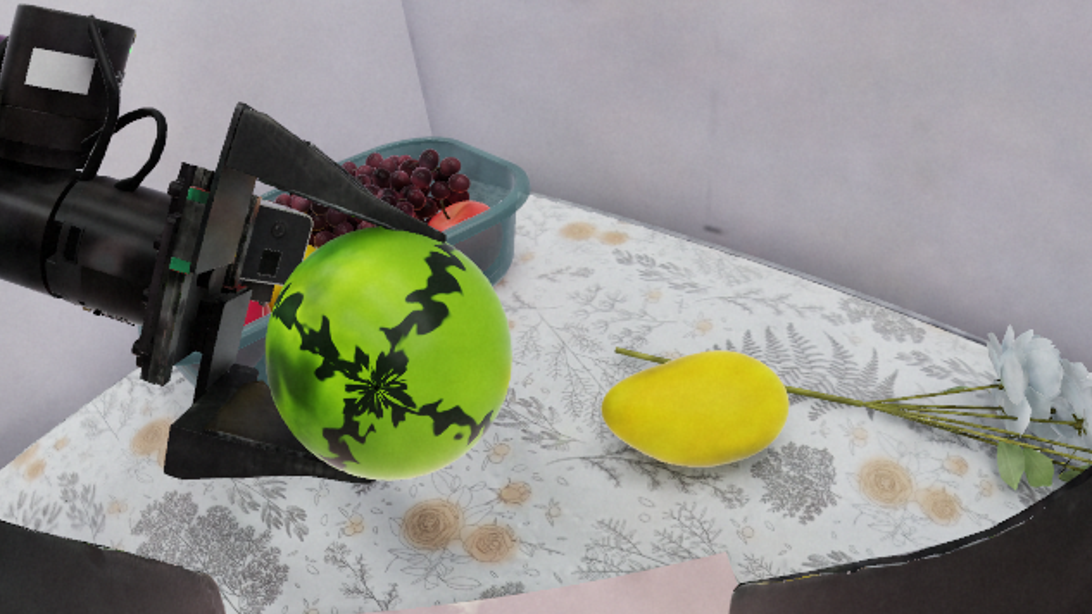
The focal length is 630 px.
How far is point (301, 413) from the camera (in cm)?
18.0
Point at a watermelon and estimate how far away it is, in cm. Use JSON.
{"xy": [390, 400], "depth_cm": 17.3}
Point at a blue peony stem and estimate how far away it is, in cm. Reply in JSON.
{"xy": [1020, 399], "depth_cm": 29.6}
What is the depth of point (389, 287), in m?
0.177
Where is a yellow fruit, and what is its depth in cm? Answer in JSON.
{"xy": [661, 414], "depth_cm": 33.8}
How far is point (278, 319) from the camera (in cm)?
18.5
